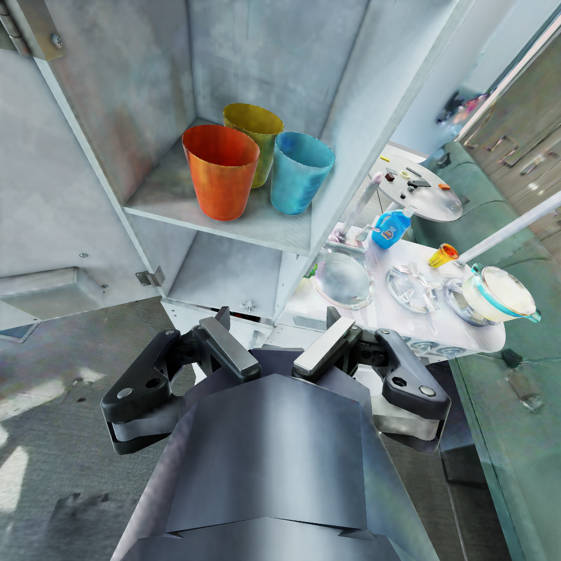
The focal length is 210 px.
- gripper advance to level with the red cup at pixel column 231, row 175: 5cm
- axial distance tip to the blue cup at pixel column 294, row 195: 11cm
- lateral correction for the sink basin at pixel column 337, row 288: 15cm right
- sideways offset of the blue cup at pixel column 294, row 195 from fingertips: 2cm right
- forward gripper travel left to the sink basin: 33cm
- the red cup at pixel column 231, row 175 lateral side relative to the gripper: left
